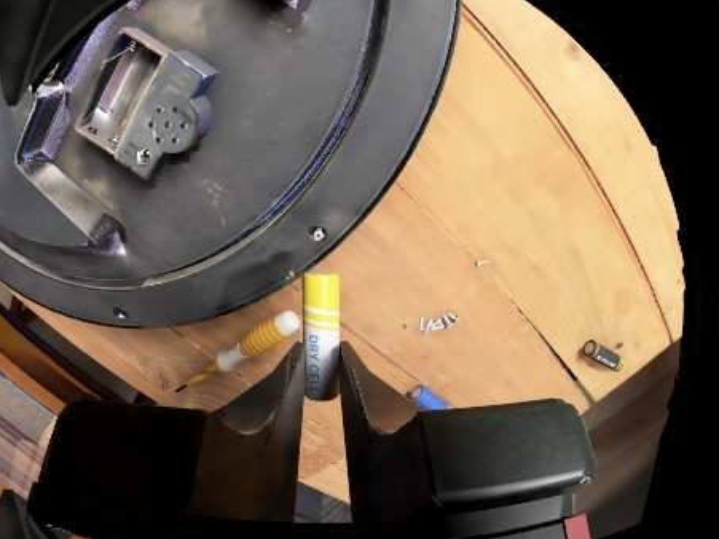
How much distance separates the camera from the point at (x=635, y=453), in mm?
1218 millimetres.
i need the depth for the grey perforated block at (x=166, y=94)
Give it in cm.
14.4 centimetres.
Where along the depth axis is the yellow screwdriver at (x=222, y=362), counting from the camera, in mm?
266 millimetres.
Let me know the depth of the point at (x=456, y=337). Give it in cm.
27.5 centimetres.
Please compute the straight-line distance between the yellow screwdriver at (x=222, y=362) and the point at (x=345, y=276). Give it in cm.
11.0 centimetres.
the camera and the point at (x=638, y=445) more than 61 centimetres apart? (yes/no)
Yes.
